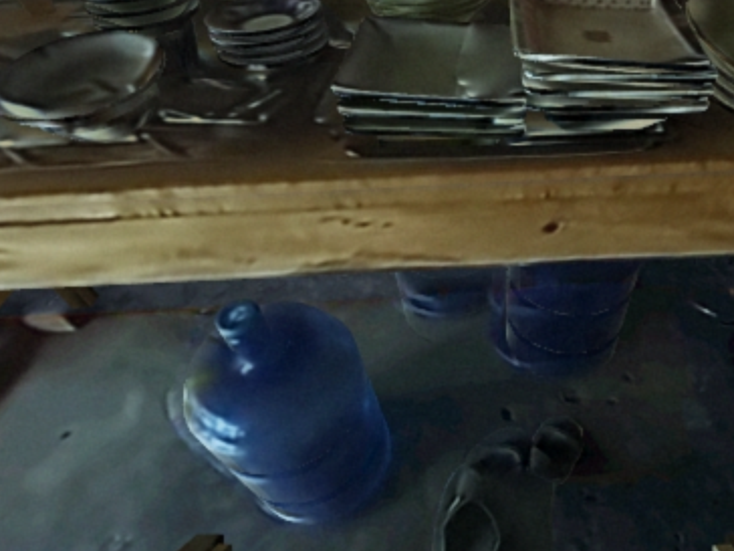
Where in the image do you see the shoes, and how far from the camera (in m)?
[486, 467], 0.832 m

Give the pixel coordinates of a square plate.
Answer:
[565,37]

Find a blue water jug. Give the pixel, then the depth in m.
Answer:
[291, 447], 0.676 m

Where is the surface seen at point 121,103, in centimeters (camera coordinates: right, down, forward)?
(-15.1, -11.2, 35.5)

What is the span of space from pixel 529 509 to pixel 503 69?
0.739 meters

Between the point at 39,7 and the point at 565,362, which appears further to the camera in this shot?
the point at 565,362

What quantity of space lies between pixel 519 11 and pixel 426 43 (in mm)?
76

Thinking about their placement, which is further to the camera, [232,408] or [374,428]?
[374,428]

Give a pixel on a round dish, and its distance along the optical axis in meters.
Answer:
(47, 89), 0.404 meters

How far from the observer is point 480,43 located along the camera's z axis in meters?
0.333

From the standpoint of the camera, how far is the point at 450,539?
2.541 feet

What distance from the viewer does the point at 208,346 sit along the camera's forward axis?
0.745m

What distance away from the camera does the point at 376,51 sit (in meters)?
0.327

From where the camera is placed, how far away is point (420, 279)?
949 mm

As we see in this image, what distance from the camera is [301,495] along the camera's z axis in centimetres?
78.2

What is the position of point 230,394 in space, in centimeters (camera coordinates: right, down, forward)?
(-16.3, 15.5, 67.5)

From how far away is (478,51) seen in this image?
0.332m

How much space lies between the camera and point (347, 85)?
288mm

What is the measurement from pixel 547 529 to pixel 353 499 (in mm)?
337

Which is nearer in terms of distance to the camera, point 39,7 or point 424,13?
point 424,13

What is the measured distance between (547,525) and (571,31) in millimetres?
764
